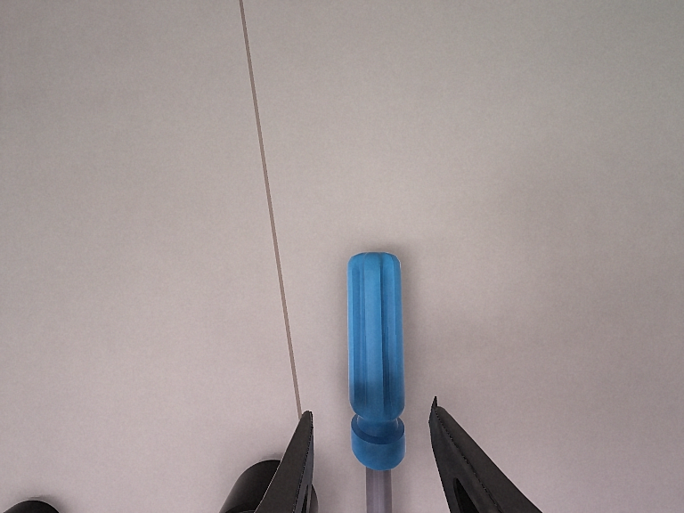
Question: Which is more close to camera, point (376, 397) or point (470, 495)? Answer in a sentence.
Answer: For point (376, 397) versus point (470, 495), closer to the camera is point (470, 495).

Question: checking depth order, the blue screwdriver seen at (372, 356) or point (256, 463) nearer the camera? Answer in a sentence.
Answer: Out of the blue screwdriver seen at (372, 356) and point (256, 463), closest to the camera is the blue screwdriver seen at (372, 356).

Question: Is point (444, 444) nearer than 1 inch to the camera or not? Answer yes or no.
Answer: no

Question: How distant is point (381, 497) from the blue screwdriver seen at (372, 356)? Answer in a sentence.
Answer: Taking depth into account, the blue screwdriver seen at (372, 356) and point (381, 497) are 2.4 inches apart.

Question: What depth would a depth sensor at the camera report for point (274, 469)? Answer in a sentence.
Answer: The photo places point (274, 469) at a depth of 4.1 inches.

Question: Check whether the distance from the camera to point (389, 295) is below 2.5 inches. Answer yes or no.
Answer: no

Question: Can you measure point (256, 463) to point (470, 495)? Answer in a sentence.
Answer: Point (470, 495) lies at a distance from point (256, 463) of about 3.9 inches.

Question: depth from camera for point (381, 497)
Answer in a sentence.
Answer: The camera is separated from point (381, 497) by 3.7 inches.

